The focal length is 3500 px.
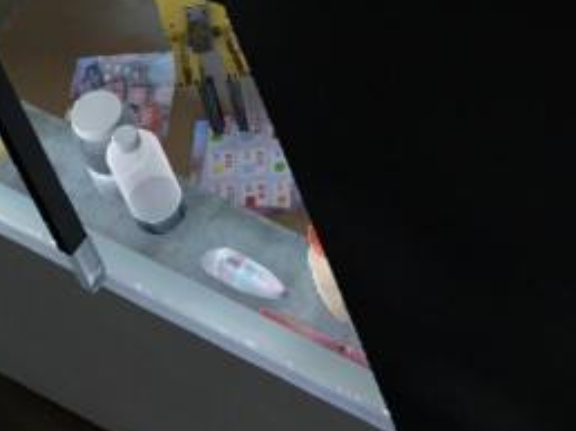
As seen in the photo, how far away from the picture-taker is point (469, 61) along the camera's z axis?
2497 mm

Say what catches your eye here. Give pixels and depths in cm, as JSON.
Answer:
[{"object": "translucent white bottle", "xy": [146, 199], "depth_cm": 369.1}]

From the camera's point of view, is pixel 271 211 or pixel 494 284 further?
pixel 271 211

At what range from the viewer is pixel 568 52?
239.3 cm

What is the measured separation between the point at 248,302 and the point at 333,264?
2.315 ft

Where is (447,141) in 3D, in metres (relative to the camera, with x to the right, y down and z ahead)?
(0.120, -0.055, 2.632)

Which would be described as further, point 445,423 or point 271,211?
point 271,211

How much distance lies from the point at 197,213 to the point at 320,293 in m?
0.22

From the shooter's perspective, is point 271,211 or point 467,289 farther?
point 271,211

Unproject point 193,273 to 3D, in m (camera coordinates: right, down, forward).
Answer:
(-0.101, 0.062, 3.712)

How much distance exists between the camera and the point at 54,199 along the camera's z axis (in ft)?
11.64

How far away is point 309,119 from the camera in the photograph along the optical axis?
108.57 inches

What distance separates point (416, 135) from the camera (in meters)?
2.66

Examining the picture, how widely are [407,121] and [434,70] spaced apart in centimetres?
10.8

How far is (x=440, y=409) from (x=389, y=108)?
522mm

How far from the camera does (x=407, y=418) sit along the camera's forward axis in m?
3.17

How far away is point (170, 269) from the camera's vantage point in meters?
3.72

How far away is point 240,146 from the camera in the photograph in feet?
13.11
